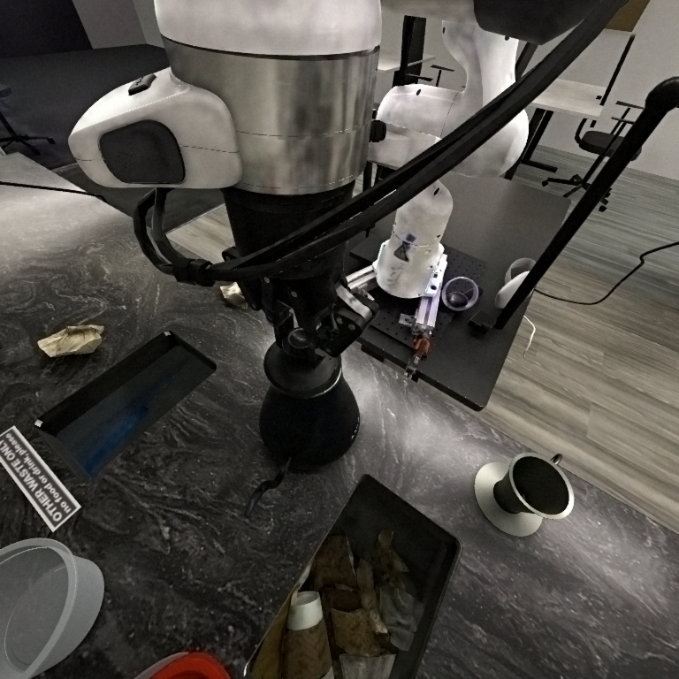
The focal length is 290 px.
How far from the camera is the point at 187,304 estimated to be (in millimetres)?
600

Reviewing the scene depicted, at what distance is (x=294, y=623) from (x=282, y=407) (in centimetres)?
39.8

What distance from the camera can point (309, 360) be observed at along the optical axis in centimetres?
28.0

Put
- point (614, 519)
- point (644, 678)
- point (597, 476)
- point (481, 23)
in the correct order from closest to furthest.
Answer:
point (481, 23), point (644, 678), point (614, 519), point (597, 476)

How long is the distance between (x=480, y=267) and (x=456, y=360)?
1.240ft

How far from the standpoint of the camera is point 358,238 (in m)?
0.999

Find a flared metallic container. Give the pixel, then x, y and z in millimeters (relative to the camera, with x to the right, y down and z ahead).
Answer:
[529, 483], at (253, 192, 393)

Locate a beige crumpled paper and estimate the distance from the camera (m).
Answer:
(59, 343), 0.473 m

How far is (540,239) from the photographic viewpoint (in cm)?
106.0

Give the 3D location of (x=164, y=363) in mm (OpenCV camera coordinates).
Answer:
(-450, 62, 755)

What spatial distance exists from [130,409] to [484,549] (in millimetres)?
777

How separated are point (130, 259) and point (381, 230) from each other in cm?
75.2

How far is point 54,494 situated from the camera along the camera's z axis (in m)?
0.381

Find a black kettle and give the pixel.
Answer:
(290, 420)

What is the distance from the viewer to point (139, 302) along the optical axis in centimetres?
59.6

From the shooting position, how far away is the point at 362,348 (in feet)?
2.950

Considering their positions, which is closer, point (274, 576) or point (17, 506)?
point (274, 576)

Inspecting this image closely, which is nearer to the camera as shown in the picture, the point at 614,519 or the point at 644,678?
the point at 644,678

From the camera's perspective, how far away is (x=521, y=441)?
1353mm

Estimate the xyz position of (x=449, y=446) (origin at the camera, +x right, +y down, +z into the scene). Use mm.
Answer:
(168, 164, 449)
